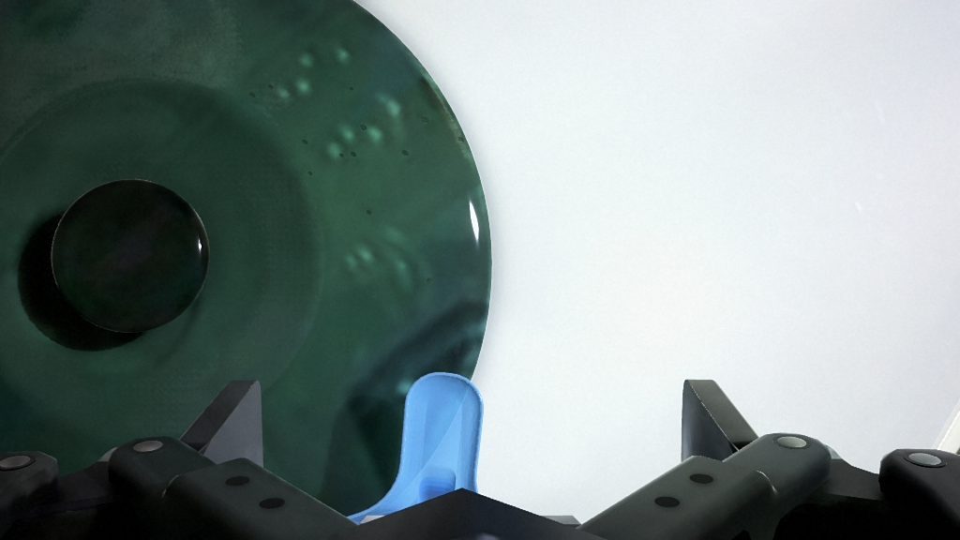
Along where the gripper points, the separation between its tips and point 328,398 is 12.7 cm.
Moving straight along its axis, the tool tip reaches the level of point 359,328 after 13.4 cm.
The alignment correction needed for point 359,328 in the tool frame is 4.2 cm to the left and 1.6 cm down.
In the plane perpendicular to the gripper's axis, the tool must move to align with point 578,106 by 3.9 cm to the right and 6.3 cm up.
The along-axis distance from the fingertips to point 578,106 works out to 16.9 cm.
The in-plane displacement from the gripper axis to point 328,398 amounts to 5.3 cm to the left and 4.1 cm down.
